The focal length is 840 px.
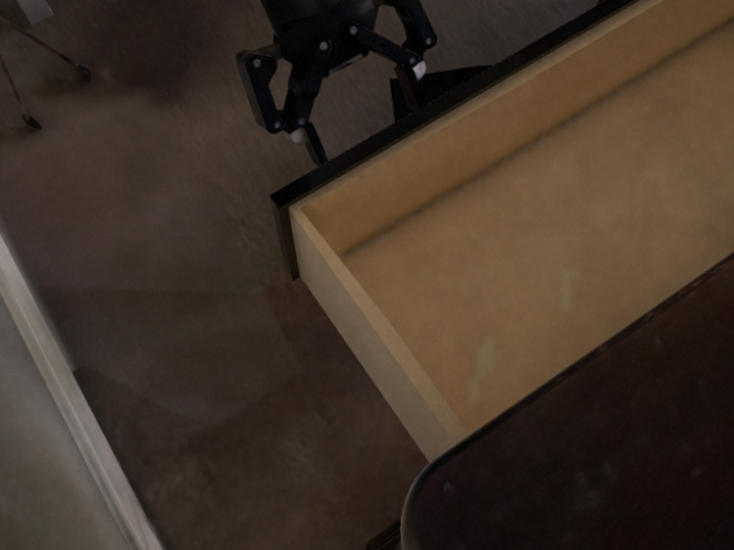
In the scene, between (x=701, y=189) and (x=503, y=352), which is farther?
(x=701, y=189)

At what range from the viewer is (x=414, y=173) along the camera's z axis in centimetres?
65.3

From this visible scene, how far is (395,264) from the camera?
713mm

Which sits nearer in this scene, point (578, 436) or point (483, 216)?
point (578, 436)

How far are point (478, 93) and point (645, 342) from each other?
0.283m

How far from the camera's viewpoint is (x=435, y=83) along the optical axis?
122.0 centimetres

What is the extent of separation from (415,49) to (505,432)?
367mm

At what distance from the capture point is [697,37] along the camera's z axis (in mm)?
792

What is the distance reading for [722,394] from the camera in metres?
0.386

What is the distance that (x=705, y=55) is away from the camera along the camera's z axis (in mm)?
792

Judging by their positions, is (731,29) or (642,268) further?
(731,29)

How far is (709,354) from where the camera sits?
15.46 inches

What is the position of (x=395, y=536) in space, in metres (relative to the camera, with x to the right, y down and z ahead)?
(0.034, 0.312, 1.002)

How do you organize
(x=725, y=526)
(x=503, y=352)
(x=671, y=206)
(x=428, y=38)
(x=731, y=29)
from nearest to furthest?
(x=725, y=526)
(x=428, y=38)
(x=503, y=352)
(x=671, y=206)
(x=731, y=29)

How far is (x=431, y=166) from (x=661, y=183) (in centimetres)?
22.9

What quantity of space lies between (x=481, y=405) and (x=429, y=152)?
0.207 meters

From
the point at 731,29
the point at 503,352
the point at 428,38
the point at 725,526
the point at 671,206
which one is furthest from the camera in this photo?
the point at 731,29

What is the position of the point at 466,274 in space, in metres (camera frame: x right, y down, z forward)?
(0.085, 0.000, 0.711)

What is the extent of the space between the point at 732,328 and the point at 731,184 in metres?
0.395

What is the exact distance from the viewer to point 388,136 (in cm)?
59.9

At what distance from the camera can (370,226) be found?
69.9 centimetres

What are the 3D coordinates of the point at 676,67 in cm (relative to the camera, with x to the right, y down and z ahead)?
(29.6, -19.9, 78.6)

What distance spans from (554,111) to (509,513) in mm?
444
